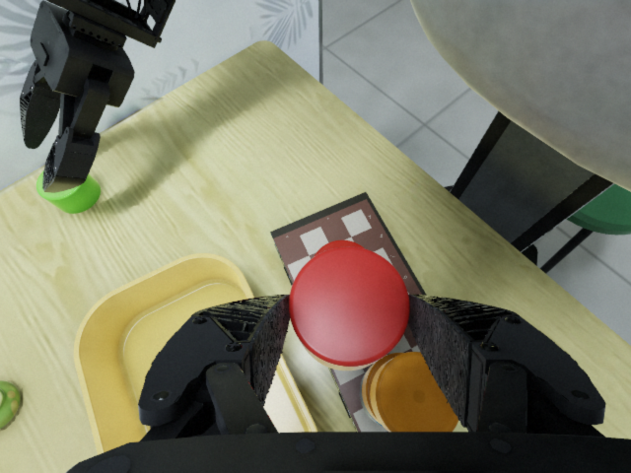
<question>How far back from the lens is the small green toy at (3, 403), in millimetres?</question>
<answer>350</answer>
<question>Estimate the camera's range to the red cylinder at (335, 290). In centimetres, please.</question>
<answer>16.0</answer>
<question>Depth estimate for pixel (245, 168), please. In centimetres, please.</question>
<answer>47.4</answer>
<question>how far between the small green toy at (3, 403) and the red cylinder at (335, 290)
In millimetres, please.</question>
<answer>383</answer>
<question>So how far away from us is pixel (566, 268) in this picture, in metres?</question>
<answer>1.165</answer>
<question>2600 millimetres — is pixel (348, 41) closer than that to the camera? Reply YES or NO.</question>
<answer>YES.</answer>
